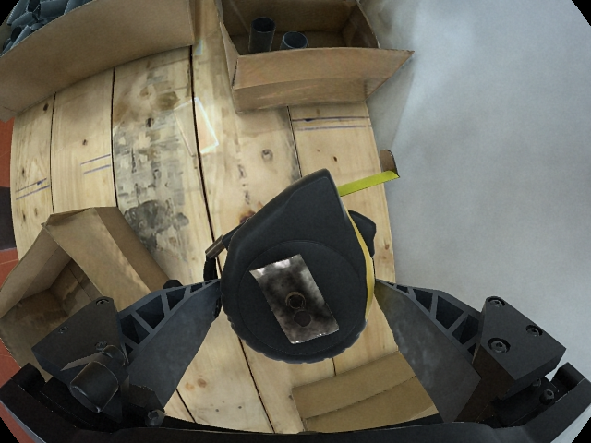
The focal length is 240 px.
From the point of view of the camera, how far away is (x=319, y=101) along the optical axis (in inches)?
10.76

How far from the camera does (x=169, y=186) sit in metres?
0.245

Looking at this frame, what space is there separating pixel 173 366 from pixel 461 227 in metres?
0.233

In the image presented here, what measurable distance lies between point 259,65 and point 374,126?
0.183 m

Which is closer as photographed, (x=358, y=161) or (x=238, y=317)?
(x=238, y=317)

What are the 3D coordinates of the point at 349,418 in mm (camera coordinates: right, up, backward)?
(62, -226, -211)

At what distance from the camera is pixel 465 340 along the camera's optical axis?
0.060 m

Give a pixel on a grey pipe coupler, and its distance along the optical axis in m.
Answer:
(263,29), 0.228 m

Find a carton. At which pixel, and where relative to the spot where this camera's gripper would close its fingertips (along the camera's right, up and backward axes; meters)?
[313, 396], offset (0.021, -0.197, -0.143)

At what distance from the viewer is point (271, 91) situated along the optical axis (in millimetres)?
221

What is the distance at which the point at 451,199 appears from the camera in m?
0.196

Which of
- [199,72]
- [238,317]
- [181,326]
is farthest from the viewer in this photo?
[199,72]

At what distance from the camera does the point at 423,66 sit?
0.179 metres

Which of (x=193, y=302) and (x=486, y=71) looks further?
(x=486, y=71)

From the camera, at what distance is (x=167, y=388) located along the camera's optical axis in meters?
0.055

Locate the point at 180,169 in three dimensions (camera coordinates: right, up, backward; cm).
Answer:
(-12.8, 5.8, -24.7)

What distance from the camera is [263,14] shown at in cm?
21.9

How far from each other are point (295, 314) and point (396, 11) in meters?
0.295

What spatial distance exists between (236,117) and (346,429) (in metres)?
0.373
